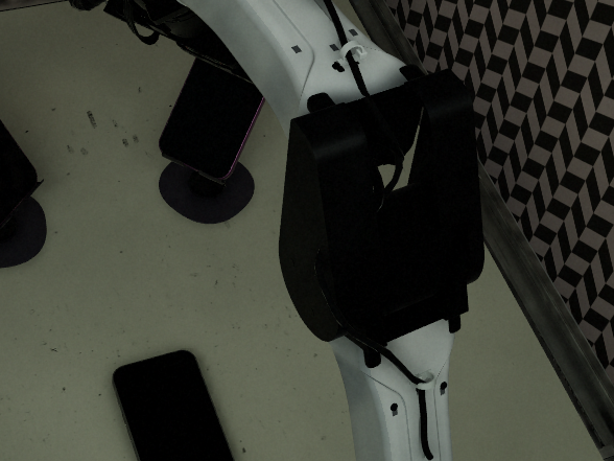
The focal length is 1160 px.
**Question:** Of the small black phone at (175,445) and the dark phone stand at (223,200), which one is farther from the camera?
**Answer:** The dark phone stand.

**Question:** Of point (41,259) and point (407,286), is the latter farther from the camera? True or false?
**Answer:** False.

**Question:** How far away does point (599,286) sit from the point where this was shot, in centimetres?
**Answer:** 104.5 centimeters.

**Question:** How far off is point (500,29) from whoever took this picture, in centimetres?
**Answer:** 110.5 centimeters.

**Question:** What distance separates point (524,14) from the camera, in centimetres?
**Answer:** 105.9 centimeters.

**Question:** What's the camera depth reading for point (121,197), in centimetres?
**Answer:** 105.2 centimeters.

